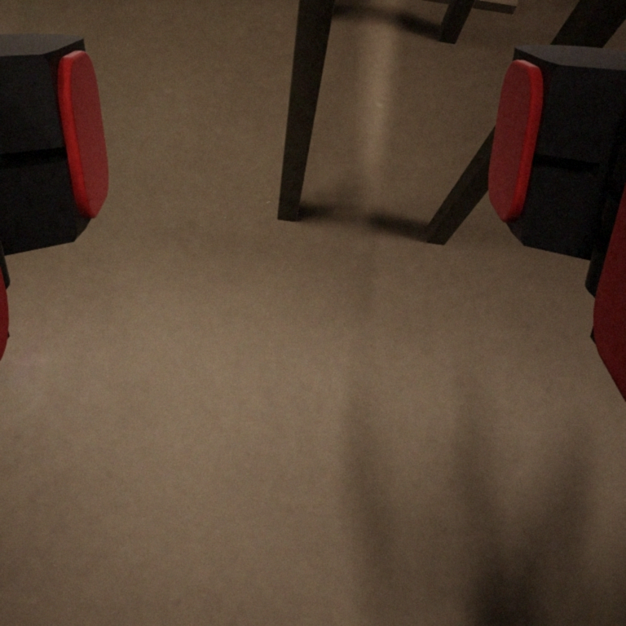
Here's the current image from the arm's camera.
distance camera to the spot at [454, 268] - 34.4 inches.
the spot at [589, 16] depth from viewpoint - 18.1 inches.
distance from camera to the spot at [19, 335] - 31.1 inches.
camera depth of the spot at [133, 180] - 34.0 inches.
the spot at [230, 85] depth estimate - 36.2 inches.
dist the spot at [230, 85] to the spot at [589, 16] - 22.7 inches.
